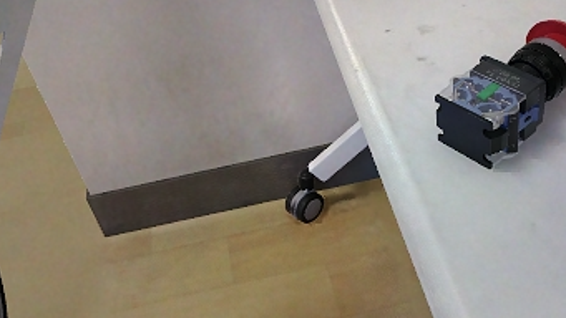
The nearer to the camera, of the red button at (498, 108) and the spot at pixel (0, 78), is the red button at (498, 108).
Comparing the spot at pixel (180, 181) with the spot at pixel (530, 134), the object at greater depth is the spot at pixel (180, 181).
From the viewpoint of this photo, the spot at pixel (105, 226) is 132cm away.
The camera is separated from the spot at pixel (292, 186) by 133cm.
The photo places the spot at pixel (191, 196) at a depth of 131cm.
The distance of the spot at pixel (292, 186) from the red button at (498, 108) is about 103cm.
The estimated depth of the spot at pixel (517, 125) from the camera is 31cm.
The vector from the spot at pixel (0, 78) to the spot at pixel (530, 134) has a length of 39cm.
